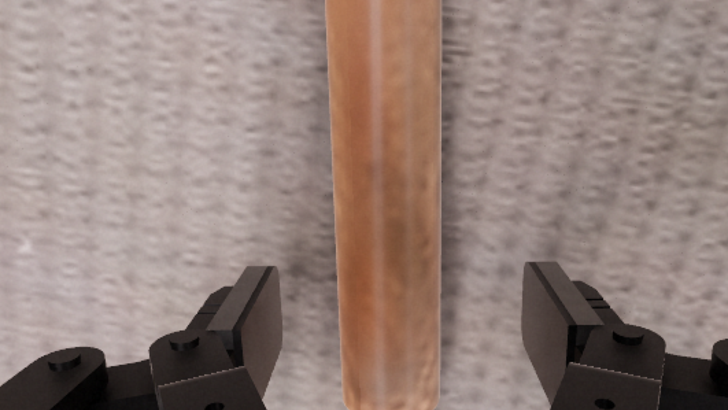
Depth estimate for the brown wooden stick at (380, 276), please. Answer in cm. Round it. 14
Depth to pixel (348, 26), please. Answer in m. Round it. 0.13
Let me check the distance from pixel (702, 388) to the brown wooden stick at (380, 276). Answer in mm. 69
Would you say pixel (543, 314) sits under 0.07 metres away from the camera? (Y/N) N
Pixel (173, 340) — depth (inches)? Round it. 4
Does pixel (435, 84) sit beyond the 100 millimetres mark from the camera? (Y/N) Y
